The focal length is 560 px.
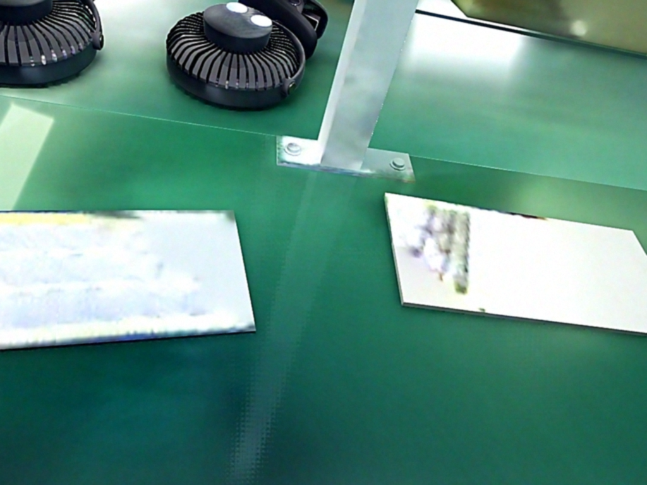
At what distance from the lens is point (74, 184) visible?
0.468 m

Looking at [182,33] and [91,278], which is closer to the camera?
[91,278]

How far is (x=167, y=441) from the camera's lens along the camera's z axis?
34.1cm

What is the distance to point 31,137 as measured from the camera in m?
0.494

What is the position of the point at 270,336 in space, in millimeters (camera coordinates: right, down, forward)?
(-39, 69, 409)

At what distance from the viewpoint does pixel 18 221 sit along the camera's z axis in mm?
425

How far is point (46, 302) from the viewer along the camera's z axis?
15.11 inches

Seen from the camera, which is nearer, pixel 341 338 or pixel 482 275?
pixel 341 338

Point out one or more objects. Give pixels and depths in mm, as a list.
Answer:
- black fan [248,38]: 581 mm
- grey metal post [369,47]: 467 mm
- white sheet [540,286]: 504 mm

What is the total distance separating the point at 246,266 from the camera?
449 millimetres

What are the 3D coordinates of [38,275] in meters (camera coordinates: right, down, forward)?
(-0.202, 0.024, 0.397)

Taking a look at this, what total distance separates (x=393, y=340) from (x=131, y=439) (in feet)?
0.655

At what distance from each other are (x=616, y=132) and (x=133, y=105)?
631 millimetres

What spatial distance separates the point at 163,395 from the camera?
360 mm

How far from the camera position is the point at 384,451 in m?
0.368

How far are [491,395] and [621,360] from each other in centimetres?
13.8

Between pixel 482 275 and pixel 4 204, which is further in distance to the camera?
pixel 482 275

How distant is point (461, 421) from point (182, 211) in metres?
0.276
